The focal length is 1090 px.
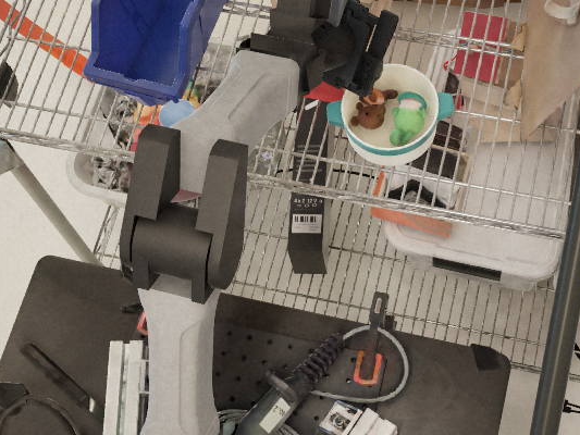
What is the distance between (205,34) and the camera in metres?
1.49

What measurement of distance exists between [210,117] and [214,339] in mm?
434

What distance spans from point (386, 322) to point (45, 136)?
0.54m

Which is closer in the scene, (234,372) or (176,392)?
(176,392)

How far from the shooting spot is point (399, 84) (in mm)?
1447

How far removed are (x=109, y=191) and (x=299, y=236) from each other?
1.167 feet

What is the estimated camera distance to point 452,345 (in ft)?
4.18

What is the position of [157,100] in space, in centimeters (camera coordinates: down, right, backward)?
(-15.9, -18.1, -148.0)

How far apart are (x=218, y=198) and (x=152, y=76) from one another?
2.193ft

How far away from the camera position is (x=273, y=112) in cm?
102.4

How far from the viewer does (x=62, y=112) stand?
1518 millimetres

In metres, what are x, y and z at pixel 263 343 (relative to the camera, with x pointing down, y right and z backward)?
(0.150, -0.031, -1.292)

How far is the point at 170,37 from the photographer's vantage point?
1.54 m

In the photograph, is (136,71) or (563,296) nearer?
(563,296)

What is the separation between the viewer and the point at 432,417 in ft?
4.08

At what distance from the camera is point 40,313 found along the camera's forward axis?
135.5cm

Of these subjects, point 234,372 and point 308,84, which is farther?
point 234,372
